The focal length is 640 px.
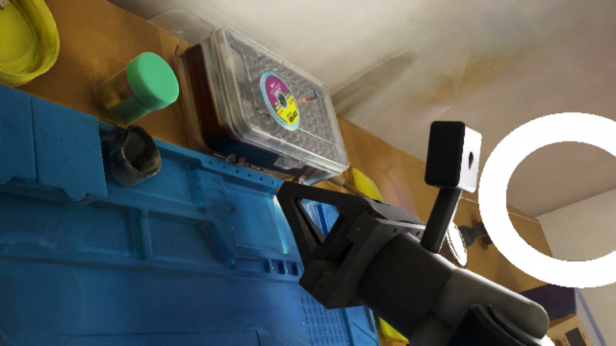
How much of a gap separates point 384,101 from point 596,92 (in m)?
0.338

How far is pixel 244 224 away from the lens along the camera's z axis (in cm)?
47.3

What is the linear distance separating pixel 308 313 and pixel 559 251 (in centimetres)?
119.4

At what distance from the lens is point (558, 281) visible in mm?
581

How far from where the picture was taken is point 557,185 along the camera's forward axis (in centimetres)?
131.4

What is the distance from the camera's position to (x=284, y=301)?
1.570 ft

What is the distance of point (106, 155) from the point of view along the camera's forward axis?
0.380 metres

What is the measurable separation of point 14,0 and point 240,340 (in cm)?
24.9

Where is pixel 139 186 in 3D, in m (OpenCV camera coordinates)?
(-0.104, 0.009, 0.393)

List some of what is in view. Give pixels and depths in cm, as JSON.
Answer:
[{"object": "small dark cylinder", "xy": [136, 160], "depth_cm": 39.4}, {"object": "ring light", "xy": [516, 251], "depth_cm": 59.2}, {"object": "small jar", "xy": [114, 101], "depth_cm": 38.8}, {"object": "desoldering braid spool", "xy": [269, 90], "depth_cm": 46.9}]

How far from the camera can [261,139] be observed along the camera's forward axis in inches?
17.97

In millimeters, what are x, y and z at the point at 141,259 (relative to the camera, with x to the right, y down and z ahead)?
(-95, 49, 363)

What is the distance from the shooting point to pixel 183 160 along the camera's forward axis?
0.435 meters

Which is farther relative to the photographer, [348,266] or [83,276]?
[348,266]

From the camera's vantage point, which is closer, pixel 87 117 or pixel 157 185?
pixel 87 117

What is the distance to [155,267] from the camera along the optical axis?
36.9cm

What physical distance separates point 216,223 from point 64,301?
0.447ft
